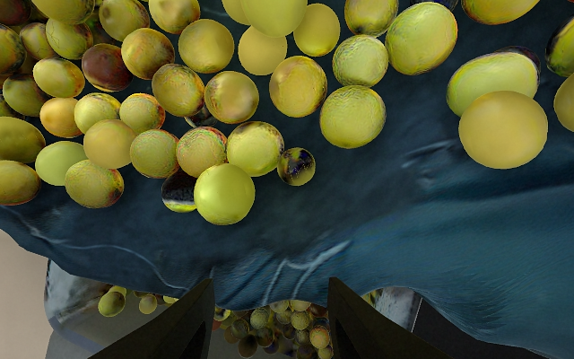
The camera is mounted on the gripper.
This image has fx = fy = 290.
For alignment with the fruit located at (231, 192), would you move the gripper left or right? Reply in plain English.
Hmm, left.
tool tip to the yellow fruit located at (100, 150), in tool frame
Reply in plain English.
Looks like 110 millimeters to the left, 33 millimeters up and 93 millimeters forward.
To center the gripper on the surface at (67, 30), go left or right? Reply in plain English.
Left, as far as I can tell.
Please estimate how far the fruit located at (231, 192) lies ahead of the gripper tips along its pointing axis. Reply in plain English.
57 millimeters more.
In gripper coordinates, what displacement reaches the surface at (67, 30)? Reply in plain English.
The fingertips will meet the surface at (67, 30) after a gripper-frame move of 135 millimeters to the left, 106 millimeters up and 128 millimeters forward.
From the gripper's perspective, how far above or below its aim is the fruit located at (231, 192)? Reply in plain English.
Moving 18 millimeters up aligns it.
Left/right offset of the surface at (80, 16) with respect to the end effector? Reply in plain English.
Estimate: 120 millimeters to the left.
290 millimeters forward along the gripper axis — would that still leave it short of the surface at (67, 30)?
no
